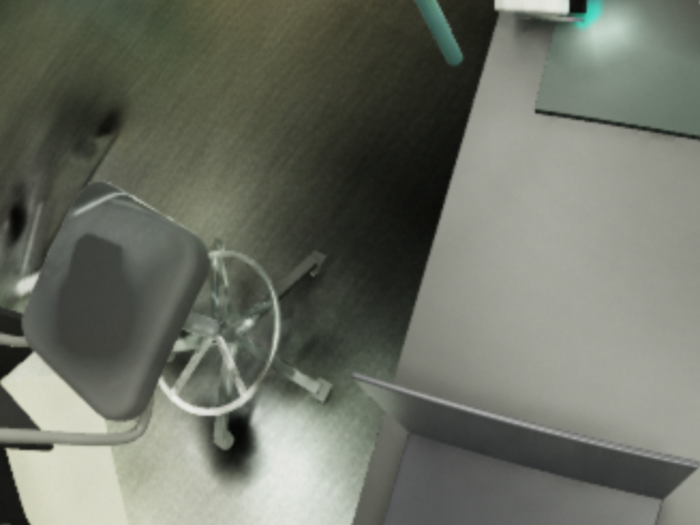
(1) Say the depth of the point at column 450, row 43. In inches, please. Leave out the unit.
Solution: 36.8
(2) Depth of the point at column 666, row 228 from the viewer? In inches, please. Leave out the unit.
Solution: 31.7
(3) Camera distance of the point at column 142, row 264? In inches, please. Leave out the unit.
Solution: 51.1
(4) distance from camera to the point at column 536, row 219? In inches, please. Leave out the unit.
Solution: 34.9
